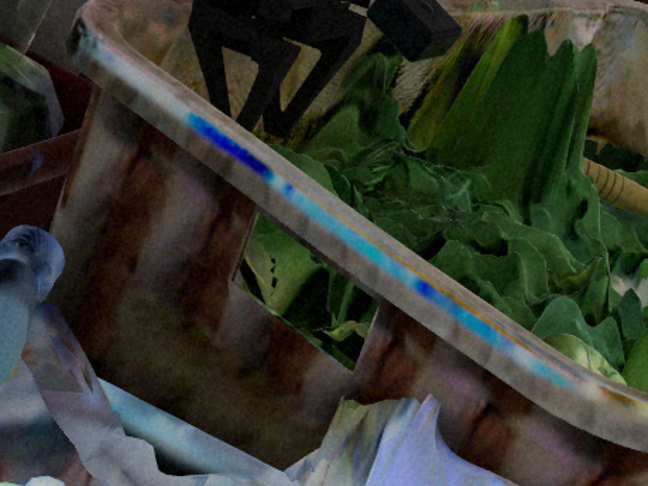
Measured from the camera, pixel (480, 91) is one hundred ninety-seven centimetres away.
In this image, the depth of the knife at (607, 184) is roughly two hundred two centimetres.
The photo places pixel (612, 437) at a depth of one hundred forty-six centimetres.
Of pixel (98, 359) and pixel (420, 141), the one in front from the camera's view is pixel (98, 359).
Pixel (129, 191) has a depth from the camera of one hundred sixty-six centimetres.
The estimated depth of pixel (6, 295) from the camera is one hundred fifty centimetres.
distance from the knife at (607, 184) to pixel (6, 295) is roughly sixty-three centimetres
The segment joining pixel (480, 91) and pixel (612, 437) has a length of fifty-five centimetres.
